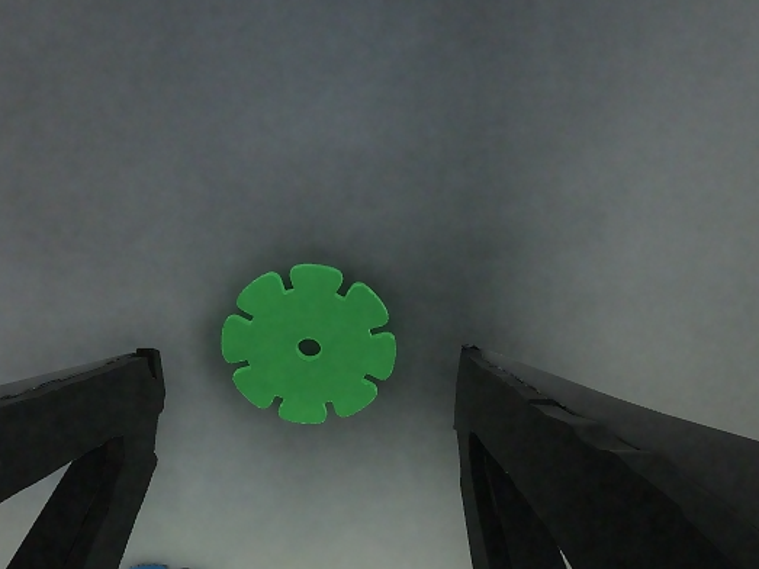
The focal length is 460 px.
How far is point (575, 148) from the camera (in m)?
0.080
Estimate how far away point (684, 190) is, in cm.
8.2
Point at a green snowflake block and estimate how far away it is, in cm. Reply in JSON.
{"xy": [264, 333], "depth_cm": 8.7}
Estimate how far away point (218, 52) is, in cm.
7.5
